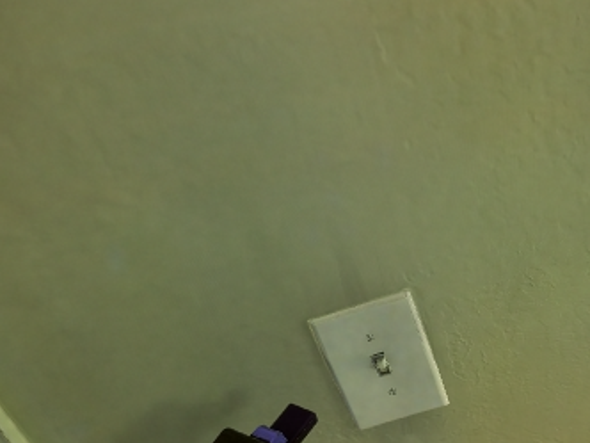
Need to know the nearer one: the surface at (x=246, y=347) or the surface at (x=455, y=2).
The surface at (x=455, y=2)
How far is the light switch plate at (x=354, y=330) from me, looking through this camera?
23.1 in
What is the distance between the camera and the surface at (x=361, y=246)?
21.7 in
